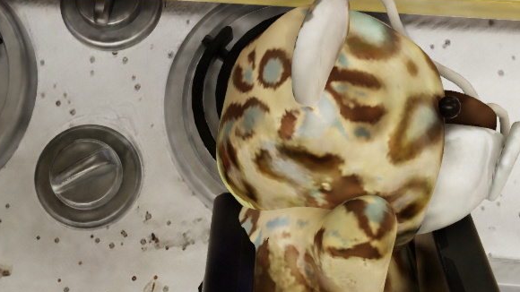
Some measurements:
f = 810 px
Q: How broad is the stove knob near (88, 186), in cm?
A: Approx. 3.6 centimeters
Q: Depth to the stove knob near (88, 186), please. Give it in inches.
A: Approx. 15.5 inches
